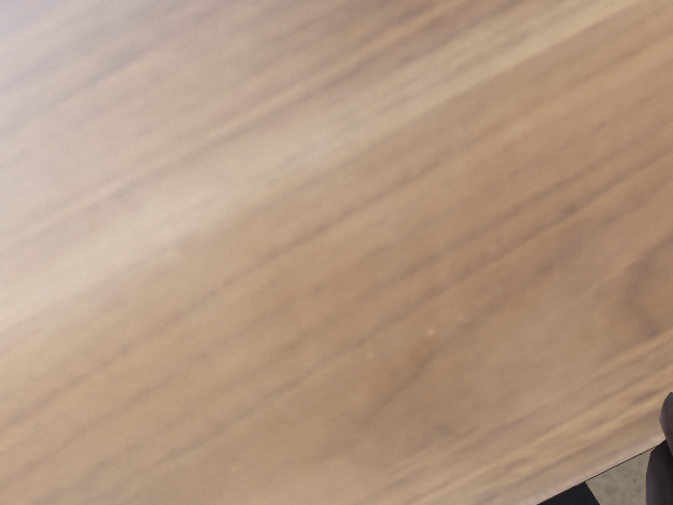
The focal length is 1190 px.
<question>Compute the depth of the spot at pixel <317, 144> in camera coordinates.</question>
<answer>Its depth is about 22.8 cm.</answer>
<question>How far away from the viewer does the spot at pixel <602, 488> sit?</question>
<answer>It's about 153.3 cm away.</answer>
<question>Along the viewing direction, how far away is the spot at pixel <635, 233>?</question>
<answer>About 25.6 cm from the camera.</answer>
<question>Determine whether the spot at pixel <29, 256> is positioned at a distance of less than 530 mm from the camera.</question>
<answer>Yes</answer>
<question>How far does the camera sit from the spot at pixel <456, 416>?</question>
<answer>27.0 cm, roughly.</answer>
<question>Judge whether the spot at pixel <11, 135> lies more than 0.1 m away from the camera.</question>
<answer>Yes</answer>
